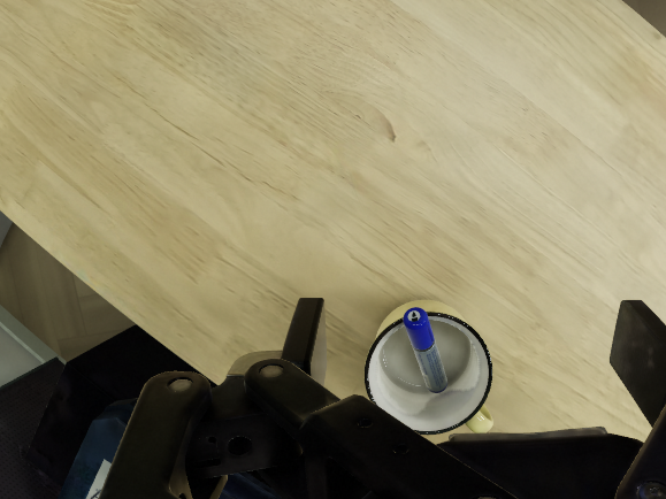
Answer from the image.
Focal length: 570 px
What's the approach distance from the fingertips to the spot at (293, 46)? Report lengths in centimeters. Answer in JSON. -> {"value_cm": 35.2}
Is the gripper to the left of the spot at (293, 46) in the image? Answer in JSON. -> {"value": false}
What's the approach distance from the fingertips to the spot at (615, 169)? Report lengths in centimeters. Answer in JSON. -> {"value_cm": 32.0}
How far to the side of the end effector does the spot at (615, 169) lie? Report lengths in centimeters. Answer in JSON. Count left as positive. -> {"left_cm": -18.3}
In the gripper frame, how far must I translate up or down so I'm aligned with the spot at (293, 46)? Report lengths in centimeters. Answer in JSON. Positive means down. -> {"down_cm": -8.4}
